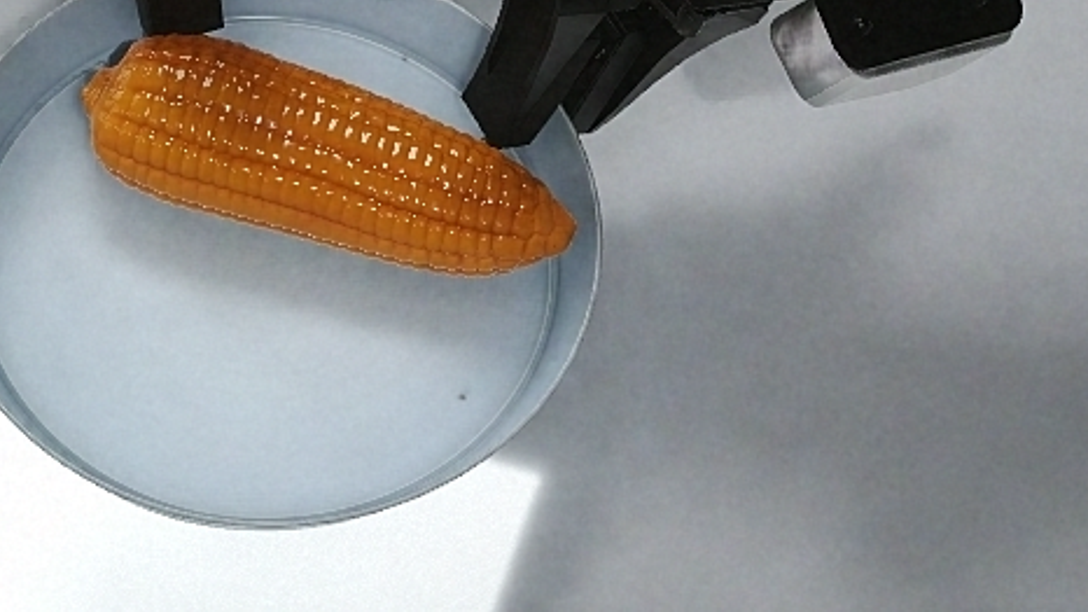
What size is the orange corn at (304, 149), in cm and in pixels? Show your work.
Physical size ≈ 13.7 cm
Endpoints: (82, 90), (576, 223)
Size in the image = √((576 - 82)² + (223 - 90)²) = 512 px
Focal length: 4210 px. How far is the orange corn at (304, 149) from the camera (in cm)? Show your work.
Depth = focal length · physical size / size in the image = 4210 · 13.7 / 512 = 112.7 cm
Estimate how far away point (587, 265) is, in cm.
113.0
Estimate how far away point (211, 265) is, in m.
1.136
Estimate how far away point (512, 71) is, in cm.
113.8
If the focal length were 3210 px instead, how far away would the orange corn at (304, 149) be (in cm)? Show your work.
Depth = focal length · physical size / size in the image = 3210 · 13.7 / 512 = 85.9 cm
